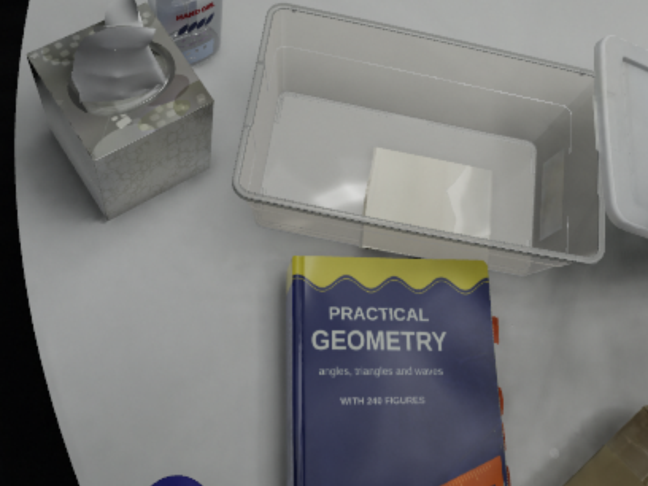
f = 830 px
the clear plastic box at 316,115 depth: 85.2 centimetres
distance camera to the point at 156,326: 75.6 centimetres
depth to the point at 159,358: 74.7 centimetres
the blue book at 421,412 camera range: 71.9 centimetres
